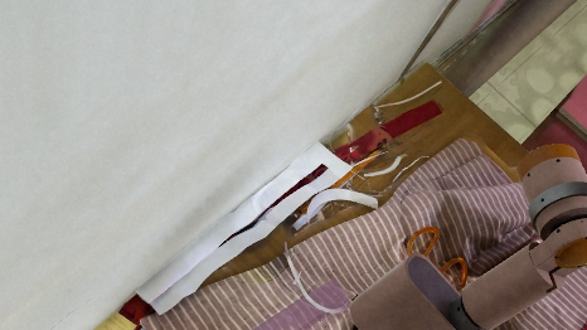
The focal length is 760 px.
[request] Camera-to-long dark red strip at [431, 111] range? Answer in centimeters.
[reply] Roughly 106.2 cm
[request] Out of point [174, 301] and point [389, 136], which is closer in?
[reply] Point [174, 301]
[request] What's the depth of the curved white strip at [328, 197] in this frame? Answer in centimeters.
[reply] Roughly 93.6 cm
[request] Say how far the slotted white paper at [184, 263] is from the long dark red strip at [431, 111]. Answer in centimeters.
[reply] Roughly 42.9 cm
